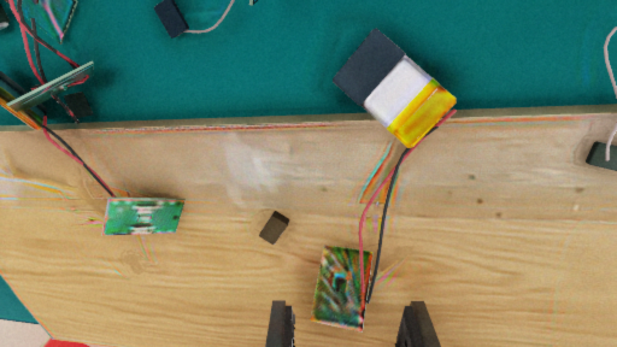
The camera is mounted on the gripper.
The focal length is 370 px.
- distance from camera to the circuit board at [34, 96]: 5in
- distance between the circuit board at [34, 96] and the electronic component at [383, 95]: 4in
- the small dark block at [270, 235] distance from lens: 5in
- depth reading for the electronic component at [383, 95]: 4in
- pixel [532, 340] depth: 5in
